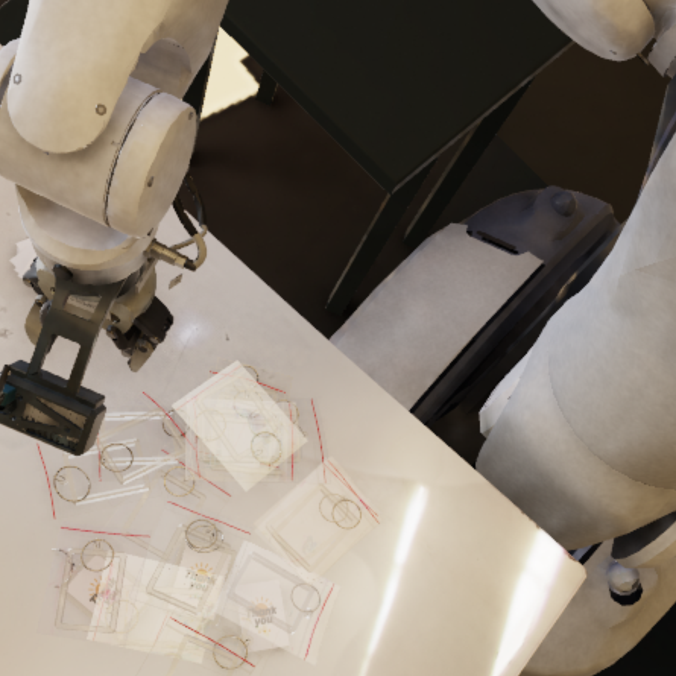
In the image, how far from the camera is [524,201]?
1485 millimetres

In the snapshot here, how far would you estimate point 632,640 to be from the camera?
1279 mm

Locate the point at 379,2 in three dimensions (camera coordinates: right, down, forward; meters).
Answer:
(0.049, -0.407, 1.237)

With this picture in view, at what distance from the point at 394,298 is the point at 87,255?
84.0 cm

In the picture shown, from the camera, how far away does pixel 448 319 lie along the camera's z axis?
1359mm

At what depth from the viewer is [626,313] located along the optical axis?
0.781 metres

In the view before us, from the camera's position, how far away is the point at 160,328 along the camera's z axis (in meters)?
0.677

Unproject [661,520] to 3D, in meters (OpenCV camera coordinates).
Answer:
(0.337, 0.190, 1.010)

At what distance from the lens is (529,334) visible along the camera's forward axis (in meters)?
1.360

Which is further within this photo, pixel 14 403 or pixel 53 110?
pixel 14 403

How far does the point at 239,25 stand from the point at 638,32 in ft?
2.003

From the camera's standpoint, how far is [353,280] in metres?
1.612

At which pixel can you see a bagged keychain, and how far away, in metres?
(193, 543), 0.742 metres

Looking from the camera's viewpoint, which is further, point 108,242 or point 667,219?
point 667,219

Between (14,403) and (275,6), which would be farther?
(275,6)

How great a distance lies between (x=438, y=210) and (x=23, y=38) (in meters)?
1.267

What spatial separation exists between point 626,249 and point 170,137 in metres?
0.388

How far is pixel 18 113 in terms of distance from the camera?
1.574 ft
